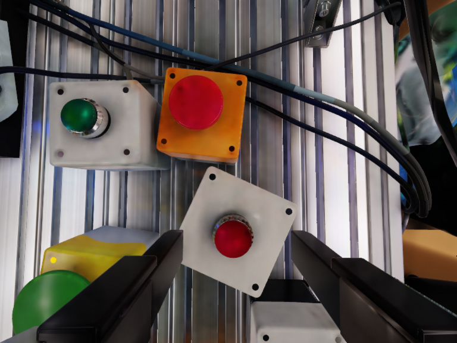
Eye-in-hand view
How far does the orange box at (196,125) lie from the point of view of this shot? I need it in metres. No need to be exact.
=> ~0.12 metres
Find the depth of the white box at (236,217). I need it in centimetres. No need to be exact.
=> ~11 centimetres
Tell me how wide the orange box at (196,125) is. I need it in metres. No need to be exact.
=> ~0.07 metres
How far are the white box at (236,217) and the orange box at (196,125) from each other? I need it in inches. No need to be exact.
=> ~3 inches
